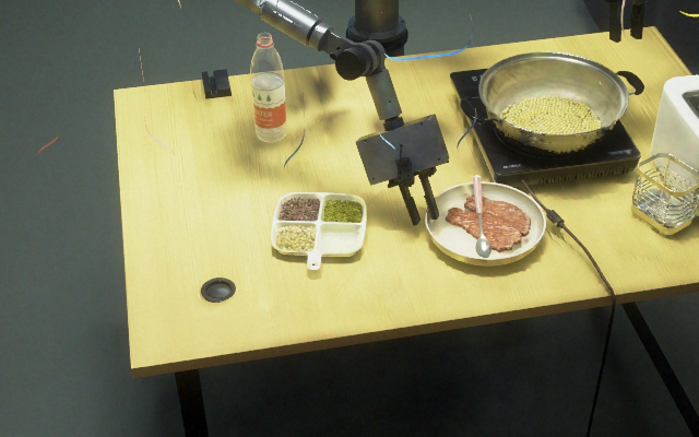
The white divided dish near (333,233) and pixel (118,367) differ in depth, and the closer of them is the white divided dish near (333,233).
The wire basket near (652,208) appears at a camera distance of 2.02m.
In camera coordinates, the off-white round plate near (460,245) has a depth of 1.95m.
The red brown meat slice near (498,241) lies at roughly 1.94m from the camera.
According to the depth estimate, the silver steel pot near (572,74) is 2.20m from the camera.
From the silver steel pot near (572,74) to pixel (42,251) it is 1.61m.
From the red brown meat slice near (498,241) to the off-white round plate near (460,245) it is 0.07m.
